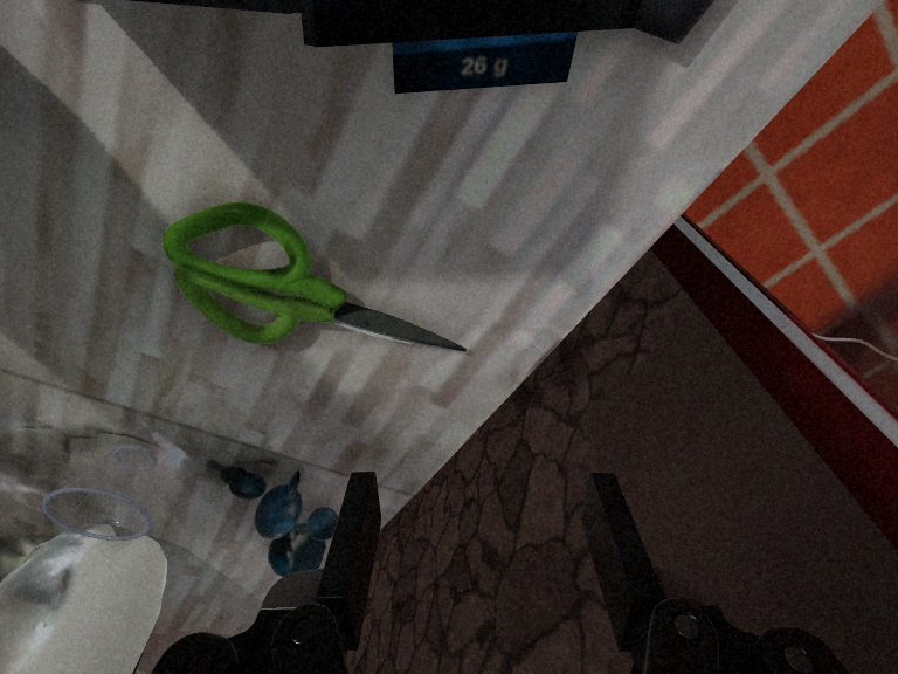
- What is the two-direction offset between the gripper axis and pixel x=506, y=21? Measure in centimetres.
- Right: 0.5 centimetres / up: 12.0 centimetres.
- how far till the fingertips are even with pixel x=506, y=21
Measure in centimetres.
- Approx. 3.7 centimetres.
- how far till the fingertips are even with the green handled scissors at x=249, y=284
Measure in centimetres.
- Approx. 8.0 centimetres.
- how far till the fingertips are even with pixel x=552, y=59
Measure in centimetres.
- Approx. 7.8 centimetres.
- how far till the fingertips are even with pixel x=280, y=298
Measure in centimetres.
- Approx. 8.5 centimetres.
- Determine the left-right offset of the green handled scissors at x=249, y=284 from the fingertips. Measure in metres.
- Left: 0.097 metres.
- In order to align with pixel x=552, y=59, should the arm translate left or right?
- Right.
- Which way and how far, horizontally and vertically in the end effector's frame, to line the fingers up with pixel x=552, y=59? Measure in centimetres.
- Right: 2.4 centimetres / up: 11.4 centimetres.
